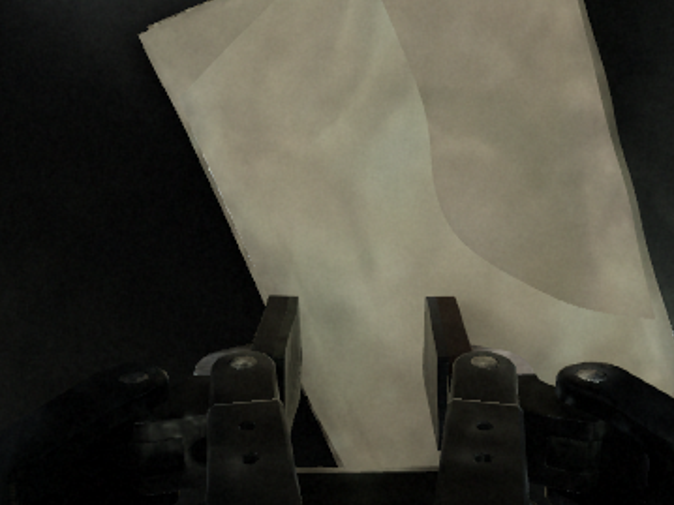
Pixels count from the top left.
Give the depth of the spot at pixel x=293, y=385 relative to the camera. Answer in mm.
Roughly 163 millimetres.
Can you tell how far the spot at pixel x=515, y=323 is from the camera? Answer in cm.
Roughly 21.4 centimetres.
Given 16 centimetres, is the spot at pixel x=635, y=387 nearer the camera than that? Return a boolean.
True
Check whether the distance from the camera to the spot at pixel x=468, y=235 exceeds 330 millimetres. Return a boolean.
False
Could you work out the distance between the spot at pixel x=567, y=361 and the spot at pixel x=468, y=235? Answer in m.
Roughly 0.049 metres.
